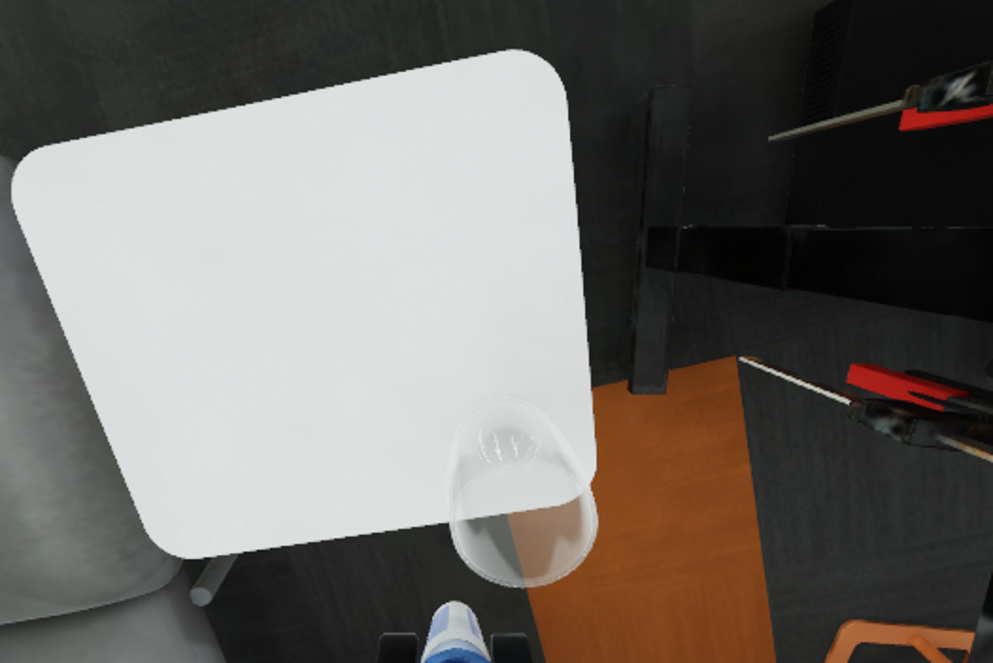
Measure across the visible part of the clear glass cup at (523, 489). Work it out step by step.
True span ≈ 7.9 cm
Edge pixels: (447, 515), (583, 470)
Apparent span = √((583 − 447)² + (515 − 470)²) = 143 px
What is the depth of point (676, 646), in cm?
114.1
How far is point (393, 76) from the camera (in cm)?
29.3
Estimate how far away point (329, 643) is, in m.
1.162
